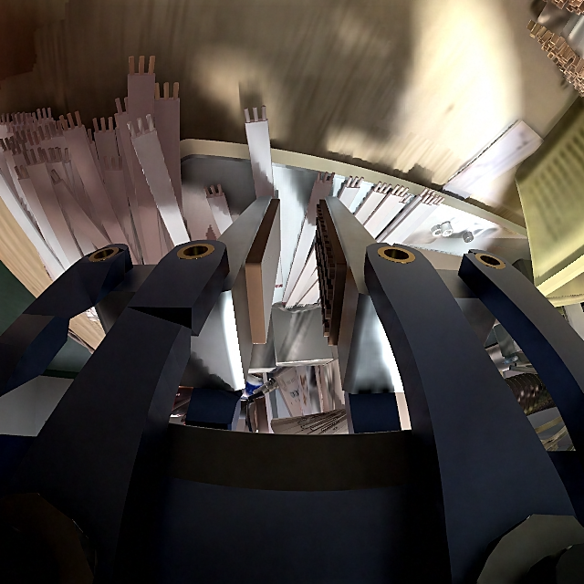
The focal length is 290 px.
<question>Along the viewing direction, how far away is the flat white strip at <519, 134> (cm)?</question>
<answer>Approx. 9 cm</answer>
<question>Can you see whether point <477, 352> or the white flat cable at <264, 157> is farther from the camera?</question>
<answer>The white flat cable at <264, 157></answer>
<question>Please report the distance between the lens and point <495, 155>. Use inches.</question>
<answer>Approx. 4 in</answer>
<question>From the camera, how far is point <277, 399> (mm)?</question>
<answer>Approx. 441 mm</answer>
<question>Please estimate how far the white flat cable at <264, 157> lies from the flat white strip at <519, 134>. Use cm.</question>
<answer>Approx. 12 cm</answer>
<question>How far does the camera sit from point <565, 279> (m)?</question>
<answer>Approx. 0.08 m</answer>
